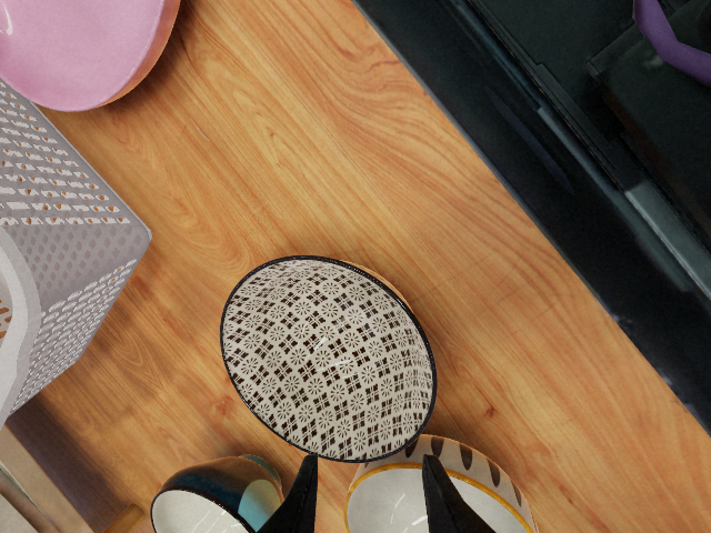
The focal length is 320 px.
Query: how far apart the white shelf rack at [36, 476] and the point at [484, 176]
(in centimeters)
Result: 50.7
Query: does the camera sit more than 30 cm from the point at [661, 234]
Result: No
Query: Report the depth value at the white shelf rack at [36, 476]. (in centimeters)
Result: 33.5
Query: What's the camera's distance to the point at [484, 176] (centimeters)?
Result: 16.9
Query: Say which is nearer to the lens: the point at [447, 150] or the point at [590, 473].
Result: point at [447, 150]
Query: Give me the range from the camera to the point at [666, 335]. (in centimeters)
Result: 17.2
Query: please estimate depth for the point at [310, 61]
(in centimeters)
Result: 18.0
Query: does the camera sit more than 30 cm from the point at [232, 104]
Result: No
